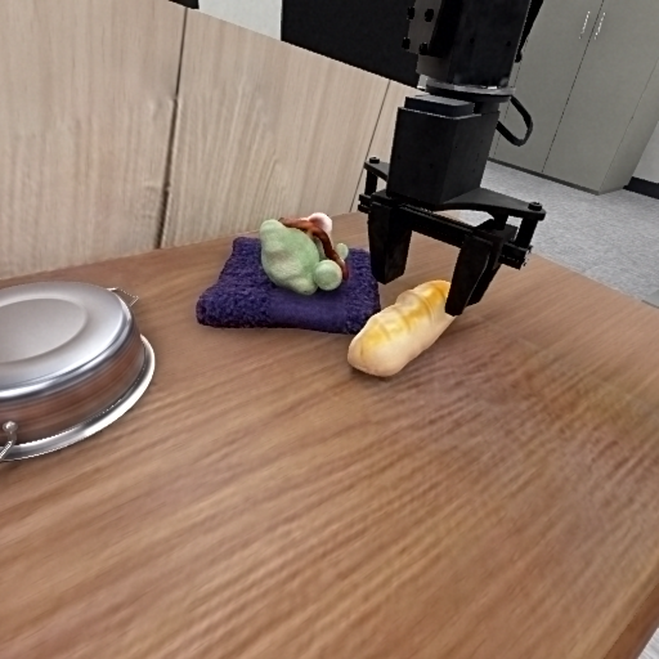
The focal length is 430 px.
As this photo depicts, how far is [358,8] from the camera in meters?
1.224

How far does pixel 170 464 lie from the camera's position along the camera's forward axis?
177mm

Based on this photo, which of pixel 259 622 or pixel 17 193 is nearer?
pixel 259 622

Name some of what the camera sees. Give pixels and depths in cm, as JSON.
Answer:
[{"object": "green plush toy", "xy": [285, 261], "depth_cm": 25.2}, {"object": "yellow toy bread", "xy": [408, 321], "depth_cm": 22.8}]

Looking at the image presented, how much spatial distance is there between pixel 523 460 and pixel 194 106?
0.299 meters

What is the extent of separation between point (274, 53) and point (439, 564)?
33.4 cm

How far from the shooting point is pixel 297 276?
257 millimetres

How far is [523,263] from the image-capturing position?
20.2 cm

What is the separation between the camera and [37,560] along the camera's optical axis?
14.3 cm

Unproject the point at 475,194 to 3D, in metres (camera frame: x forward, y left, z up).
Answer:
(0.203, -0.069, 0.064)

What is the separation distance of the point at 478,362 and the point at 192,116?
25.3 cm

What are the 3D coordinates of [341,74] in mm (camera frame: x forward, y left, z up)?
(350, -10, 208)

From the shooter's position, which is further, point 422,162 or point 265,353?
point 265,353

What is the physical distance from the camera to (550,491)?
0.181 metres

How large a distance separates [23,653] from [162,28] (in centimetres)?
31.3

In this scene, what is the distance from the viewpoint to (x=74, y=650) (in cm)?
12.4

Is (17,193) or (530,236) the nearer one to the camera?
(530,236)

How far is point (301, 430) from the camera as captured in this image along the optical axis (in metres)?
0.197
